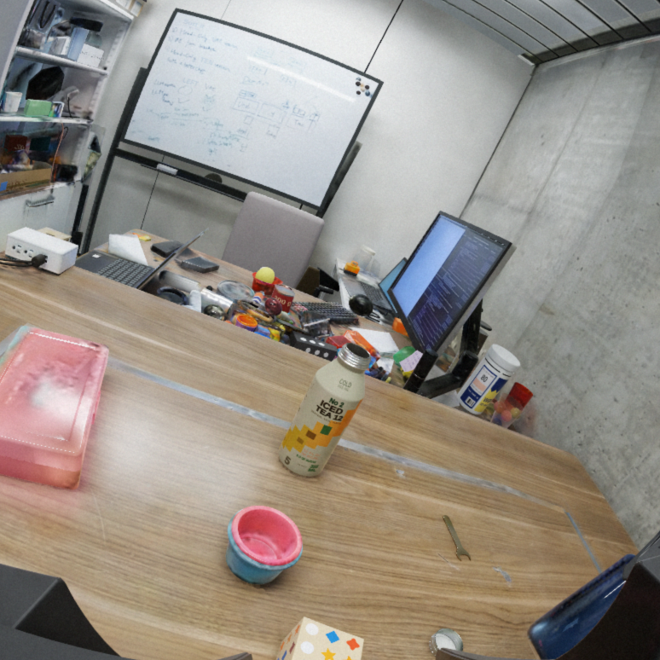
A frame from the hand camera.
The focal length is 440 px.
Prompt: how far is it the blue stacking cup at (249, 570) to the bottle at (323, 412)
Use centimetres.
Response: Close to 20.7 cm.

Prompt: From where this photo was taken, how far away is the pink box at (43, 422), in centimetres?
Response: It's about 35.6 cm away.

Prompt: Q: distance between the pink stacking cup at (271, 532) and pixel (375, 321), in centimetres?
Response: Straight line: 143.1 cm.

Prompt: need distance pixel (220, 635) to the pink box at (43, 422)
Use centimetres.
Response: About 26.2 cm apart.

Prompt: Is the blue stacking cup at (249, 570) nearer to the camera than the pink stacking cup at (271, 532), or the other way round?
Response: Going with the blue stacking cup.

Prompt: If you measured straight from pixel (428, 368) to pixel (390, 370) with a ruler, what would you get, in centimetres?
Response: roughly 35.1 cm

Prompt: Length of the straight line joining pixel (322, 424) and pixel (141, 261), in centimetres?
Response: Somewhere around 99.9 cm.

